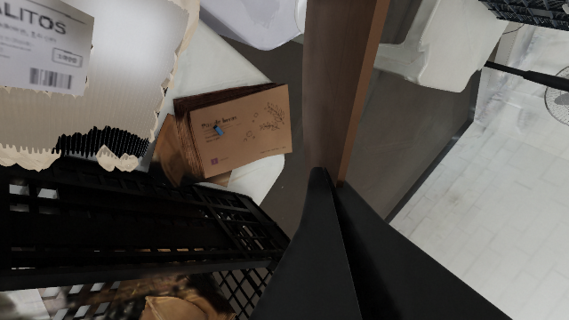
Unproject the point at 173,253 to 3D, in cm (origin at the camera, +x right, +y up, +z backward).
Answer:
(-11.2, -9.5, -27.2)

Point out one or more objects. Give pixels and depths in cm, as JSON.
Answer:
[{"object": "flat brown packet", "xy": [172, 170], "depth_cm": 39.6}]

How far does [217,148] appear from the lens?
42.1 centimetres

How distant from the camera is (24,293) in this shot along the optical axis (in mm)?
359

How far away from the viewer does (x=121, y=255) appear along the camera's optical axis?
23.1cm

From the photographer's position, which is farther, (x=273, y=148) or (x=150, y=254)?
(x=273, y=148)

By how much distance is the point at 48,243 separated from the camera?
8.15 inches

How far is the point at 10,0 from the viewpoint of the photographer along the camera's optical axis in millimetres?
178

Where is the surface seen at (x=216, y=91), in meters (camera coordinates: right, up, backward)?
(-0.100, 0.102, -0.396)

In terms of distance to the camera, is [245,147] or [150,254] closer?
[150,254]

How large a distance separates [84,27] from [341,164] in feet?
0.808

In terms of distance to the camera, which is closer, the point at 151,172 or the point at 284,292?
the point at 284,292

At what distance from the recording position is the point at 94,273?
19.9cm

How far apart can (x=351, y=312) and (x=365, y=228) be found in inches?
0.82

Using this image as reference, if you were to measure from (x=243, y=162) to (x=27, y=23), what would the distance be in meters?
0.321

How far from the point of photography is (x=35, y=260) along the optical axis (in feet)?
0.612

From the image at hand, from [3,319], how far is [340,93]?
21.20 inches

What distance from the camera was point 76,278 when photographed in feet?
0.631
